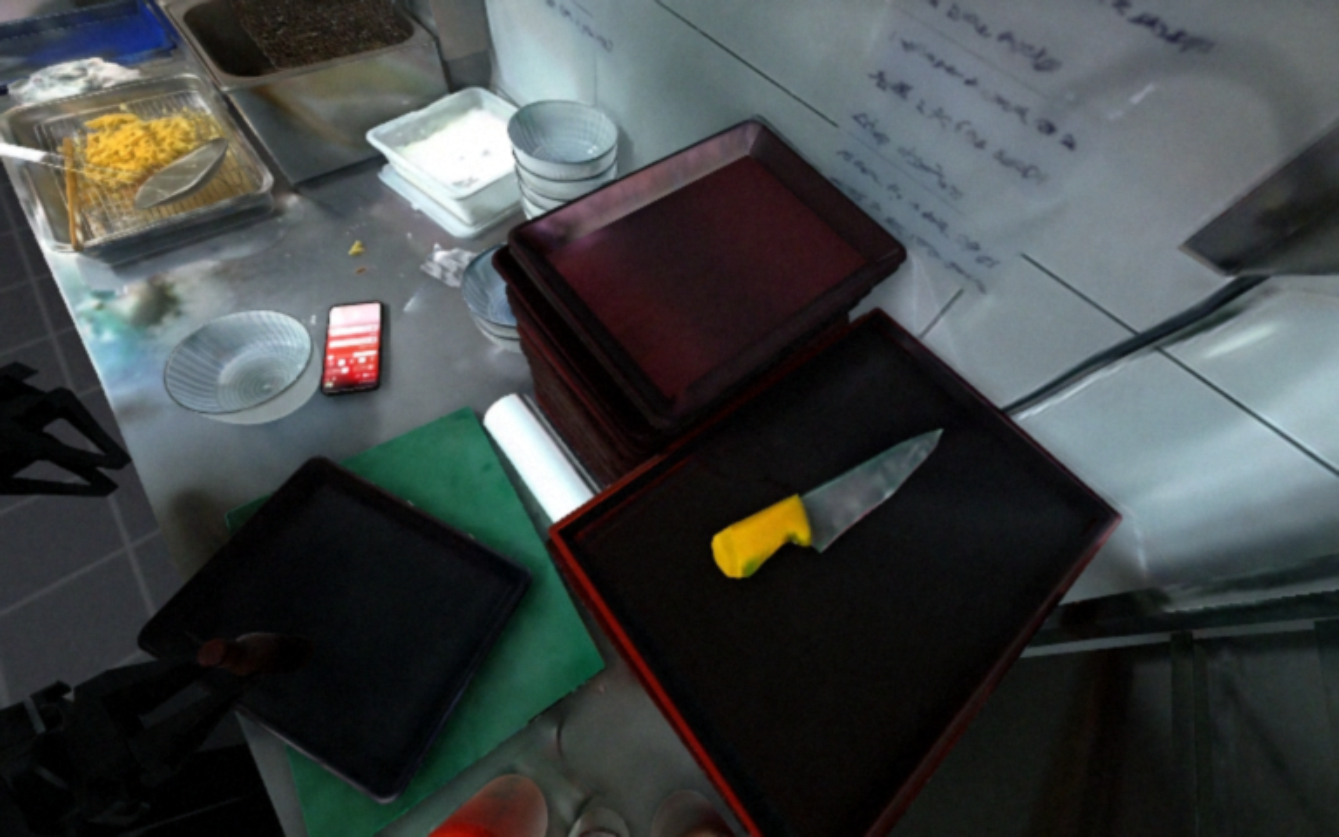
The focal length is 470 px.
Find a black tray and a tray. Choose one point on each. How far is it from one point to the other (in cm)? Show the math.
Black tray: pixel (377, 558), depth ≈ 54.8 cm
Tray: pixel (914, 611), depth ≈ 39.0 cm
Offset in the image plane ≈ 53.9 cm
Depth offset = 54.8 - 39.0 = 15.8 cm
Total distance = √(offset in the image plane² + depth offset²) = √(53.9² + 15.8²) = 56.2 cm
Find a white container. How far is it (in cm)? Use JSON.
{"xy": [468, 183], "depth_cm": 81.6}
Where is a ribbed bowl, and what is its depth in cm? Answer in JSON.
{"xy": [246, 387], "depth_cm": 61.2}
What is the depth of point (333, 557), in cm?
54.4
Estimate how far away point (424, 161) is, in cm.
83.6
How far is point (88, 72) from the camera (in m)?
0.890
